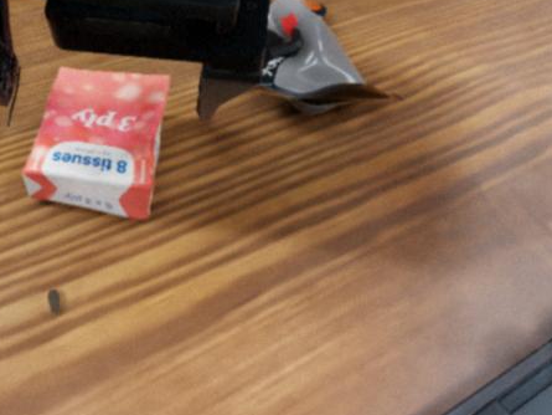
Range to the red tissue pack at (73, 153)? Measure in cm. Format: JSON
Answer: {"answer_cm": 31.4}
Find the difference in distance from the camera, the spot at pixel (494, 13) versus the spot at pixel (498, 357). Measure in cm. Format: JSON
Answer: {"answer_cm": 20.0}
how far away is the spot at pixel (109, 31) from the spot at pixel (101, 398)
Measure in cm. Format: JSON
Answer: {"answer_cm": 13.2}
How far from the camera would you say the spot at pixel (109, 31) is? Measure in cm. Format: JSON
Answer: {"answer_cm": 23.2}
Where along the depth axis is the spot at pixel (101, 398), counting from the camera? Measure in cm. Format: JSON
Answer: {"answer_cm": 26.7}
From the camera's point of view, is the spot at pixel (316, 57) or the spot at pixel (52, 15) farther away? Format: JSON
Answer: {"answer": "spot at pixel (316, 57)"}
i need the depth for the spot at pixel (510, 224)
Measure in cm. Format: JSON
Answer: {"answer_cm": 36.8}
